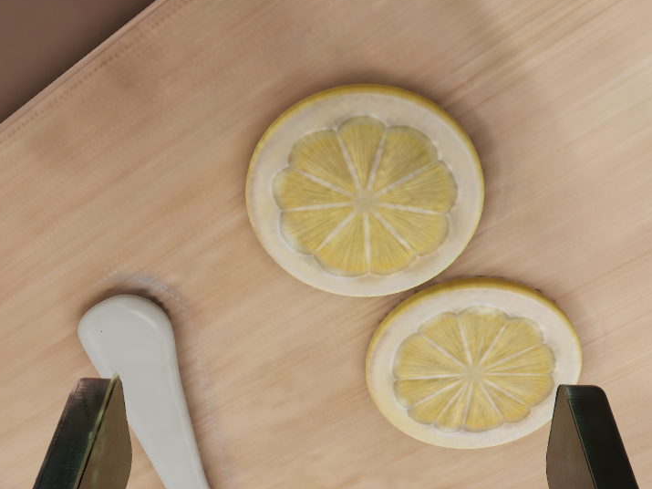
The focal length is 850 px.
Q: distance from camera to the spot at column 468, row 417 (cm)? Just the number.
A: 24.7
Q: What's the distance to the spot at column 51, row 421 from the camera position (cm)? Just the number.
A: 25.8
Q: From where this photo was taken, how far away is the spot at column 402, row 334 (cm)? Just the number.
A: 23.1
